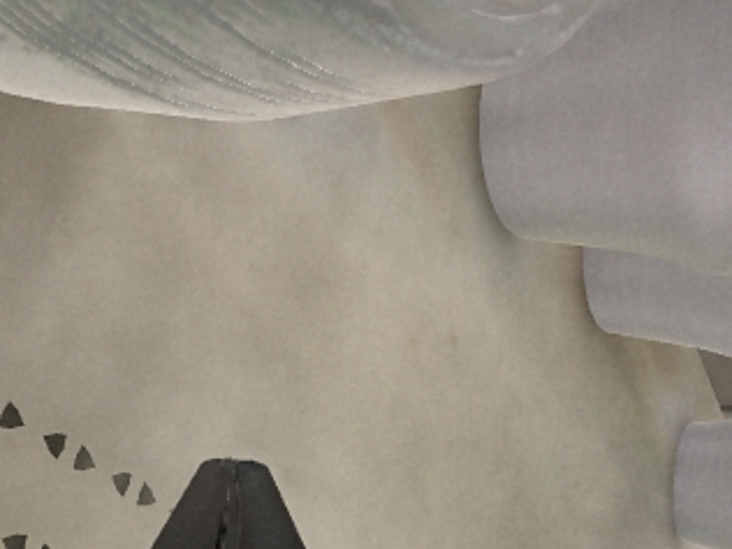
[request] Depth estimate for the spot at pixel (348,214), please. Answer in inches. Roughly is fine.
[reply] Approximately 13 inches.
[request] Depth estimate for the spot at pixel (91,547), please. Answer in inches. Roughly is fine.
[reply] Approximately 9 inches.
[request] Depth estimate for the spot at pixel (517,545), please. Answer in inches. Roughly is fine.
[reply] Approximately 18 inches.
